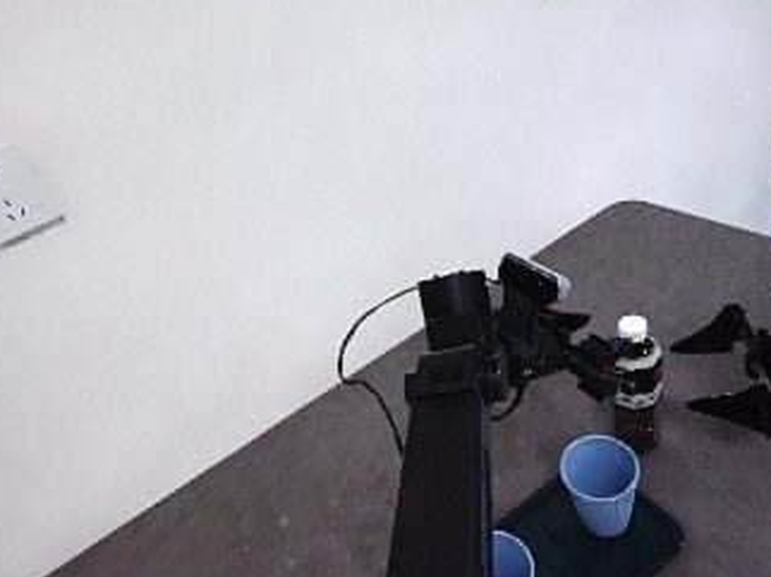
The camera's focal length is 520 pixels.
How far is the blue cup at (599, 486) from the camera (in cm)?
60.8
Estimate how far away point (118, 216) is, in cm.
66.6
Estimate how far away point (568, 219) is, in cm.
111.6
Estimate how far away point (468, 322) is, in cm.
43.3
